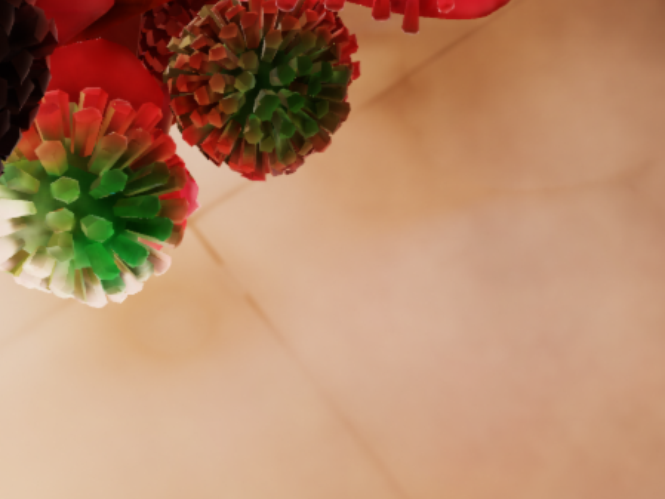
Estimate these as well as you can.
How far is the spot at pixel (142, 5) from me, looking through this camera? 15.5 in
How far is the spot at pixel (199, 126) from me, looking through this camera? 14.6 in
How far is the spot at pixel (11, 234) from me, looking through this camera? 12.4 in
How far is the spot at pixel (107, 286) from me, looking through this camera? 12.9 in
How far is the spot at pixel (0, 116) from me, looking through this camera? 9.9 in
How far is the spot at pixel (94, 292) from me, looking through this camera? 13.3 in
